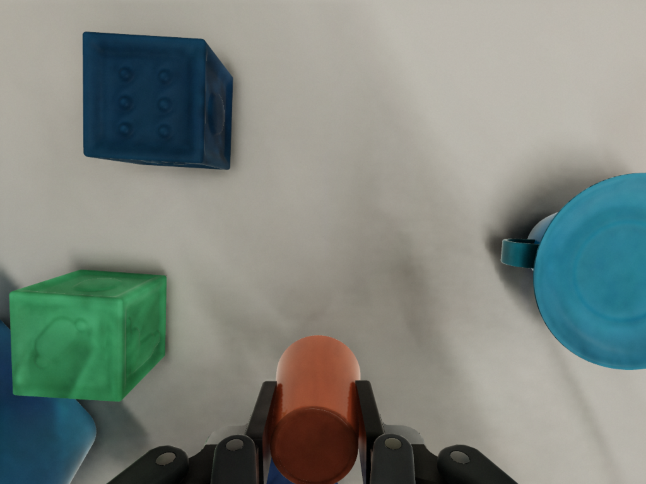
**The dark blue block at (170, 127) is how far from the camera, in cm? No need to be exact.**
The depth is 17 centimeters.

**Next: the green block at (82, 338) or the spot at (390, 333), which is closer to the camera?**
It's the green block at (82, 338).

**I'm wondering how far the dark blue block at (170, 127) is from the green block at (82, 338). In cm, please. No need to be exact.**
About 11 centimeters apart.

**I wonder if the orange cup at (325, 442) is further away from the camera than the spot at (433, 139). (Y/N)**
N

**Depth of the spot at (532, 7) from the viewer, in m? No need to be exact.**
0.21 meters or so.

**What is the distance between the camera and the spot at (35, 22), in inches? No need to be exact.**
Approximately 8 inches.

